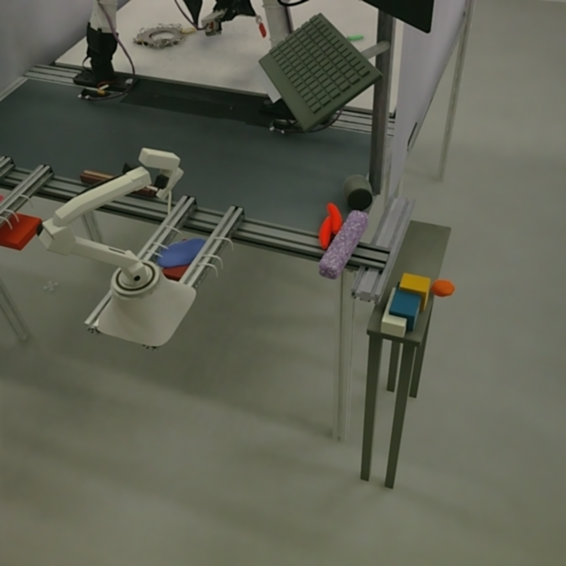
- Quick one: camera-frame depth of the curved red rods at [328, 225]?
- Approximately 4.3 ft.
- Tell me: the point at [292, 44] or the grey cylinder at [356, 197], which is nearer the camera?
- The point at [292, 44].
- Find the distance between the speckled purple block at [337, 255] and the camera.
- Approximately 4.0 ft.
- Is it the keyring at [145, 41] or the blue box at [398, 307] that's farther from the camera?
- The keyring.
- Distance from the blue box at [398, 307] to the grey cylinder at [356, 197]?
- Approximately 0.9 ft.
